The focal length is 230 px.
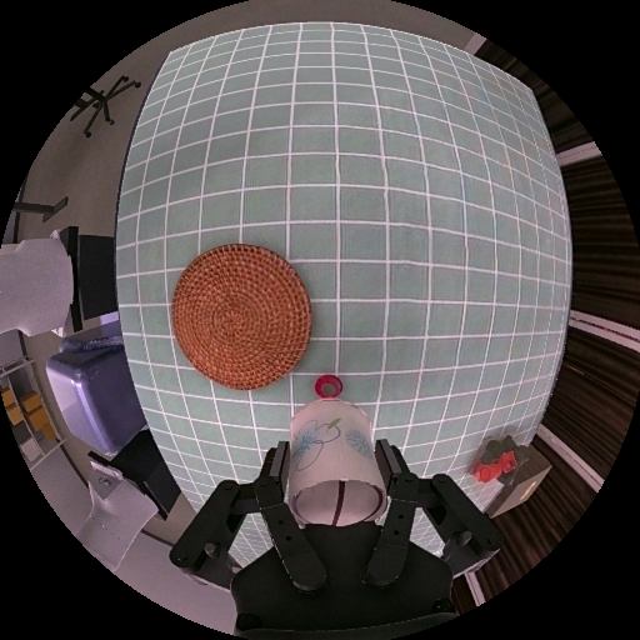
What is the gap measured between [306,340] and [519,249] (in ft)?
0.946

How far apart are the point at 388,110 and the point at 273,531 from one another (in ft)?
1.147

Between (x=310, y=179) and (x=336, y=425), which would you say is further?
(x=310, y=179)

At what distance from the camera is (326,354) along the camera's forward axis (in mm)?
225

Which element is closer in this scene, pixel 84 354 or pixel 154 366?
pixel 154 366

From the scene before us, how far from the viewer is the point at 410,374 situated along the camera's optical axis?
0.229 metres

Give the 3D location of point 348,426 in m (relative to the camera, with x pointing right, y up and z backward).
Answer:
(0.017, -0.065, -0.125)

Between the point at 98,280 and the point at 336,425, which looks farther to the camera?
the point at 98,280

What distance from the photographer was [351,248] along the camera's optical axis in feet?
0.666

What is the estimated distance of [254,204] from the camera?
194 millimetres

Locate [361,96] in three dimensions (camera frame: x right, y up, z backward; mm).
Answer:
(48, 254, -164)

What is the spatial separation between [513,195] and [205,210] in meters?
0.371

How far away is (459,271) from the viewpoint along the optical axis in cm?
20.6

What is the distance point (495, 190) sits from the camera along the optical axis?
18.4cm

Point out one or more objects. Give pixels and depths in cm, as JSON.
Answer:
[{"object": "round pink button magnet", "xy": [323, 383], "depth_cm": 22.8}, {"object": "brown woven round coaster", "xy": [268, 310], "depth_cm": 20.8}, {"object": "clear box", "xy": [515, 471], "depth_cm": 17.4}]

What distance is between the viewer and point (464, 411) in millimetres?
243

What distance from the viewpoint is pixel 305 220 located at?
19.8 cm

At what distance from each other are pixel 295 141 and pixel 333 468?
0.882 feet
